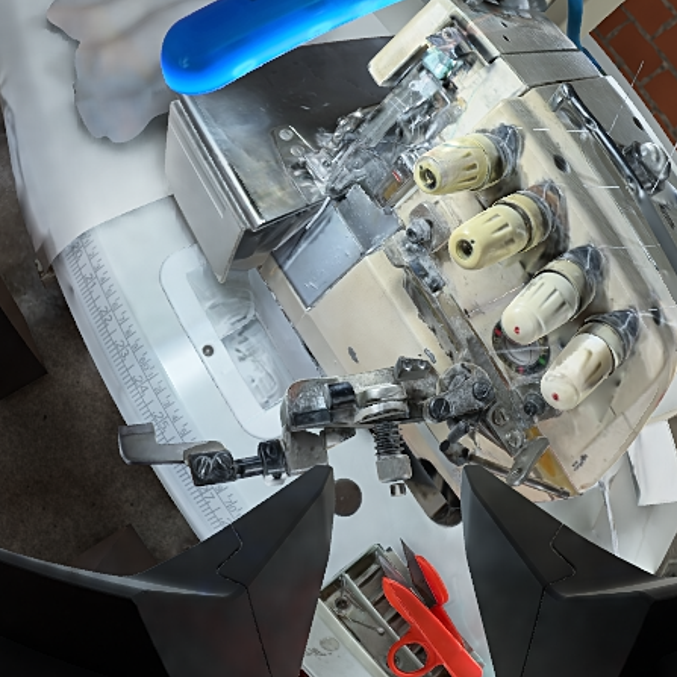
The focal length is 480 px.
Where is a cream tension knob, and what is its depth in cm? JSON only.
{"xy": [430, 176], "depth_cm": 16.1}
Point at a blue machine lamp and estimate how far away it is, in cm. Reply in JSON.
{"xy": [220, 58], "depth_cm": 10.0}
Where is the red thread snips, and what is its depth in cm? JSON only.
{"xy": [423, 629], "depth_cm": 26.4}
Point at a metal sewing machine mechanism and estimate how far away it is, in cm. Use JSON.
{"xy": [293, 455], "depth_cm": 17.6}
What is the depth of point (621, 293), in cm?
17.2
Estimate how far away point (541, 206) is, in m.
0.172
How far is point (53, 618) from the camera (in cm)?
3.4
